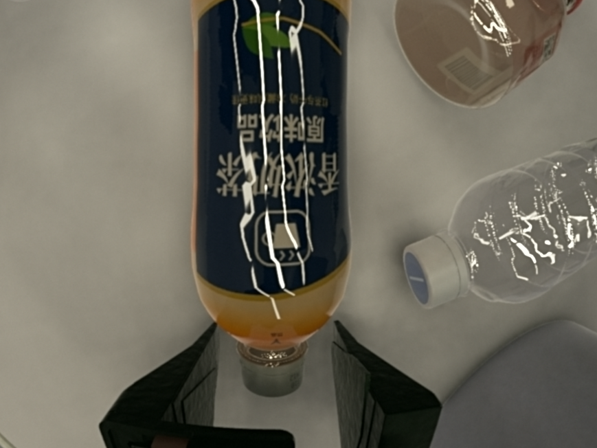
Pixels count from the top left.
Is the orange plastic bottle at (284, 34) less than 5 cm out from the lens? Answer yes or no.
no

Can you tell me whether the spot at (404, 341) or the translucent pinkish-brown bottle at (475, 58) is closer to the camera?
That's the translucent pinkish-brown bottle at (475, 58).

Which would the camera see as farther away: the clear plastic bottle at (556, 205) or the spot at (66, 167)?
That would be the spot at (66, 167).

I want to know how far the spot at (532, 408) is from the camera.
Roughly 13.6 cm from the viewpoint.

